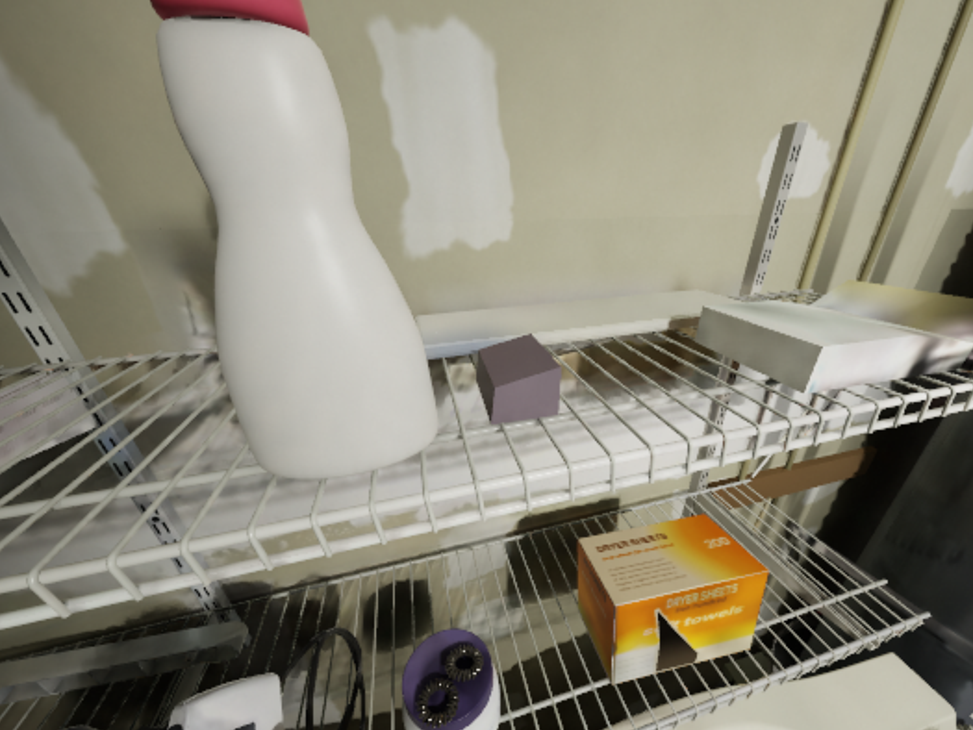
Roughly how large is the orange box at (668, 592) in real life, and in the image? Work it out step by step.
True span ≈ 22.6 cm
Edge pixels: (580, 615), (766, 568)
Span in the image = √((766 − 580)² + (615 − 568)²) = 192 px
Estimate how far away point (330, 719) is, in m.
0.77
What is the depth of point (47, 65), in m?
0.29
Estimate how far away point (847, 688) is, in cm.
62.5
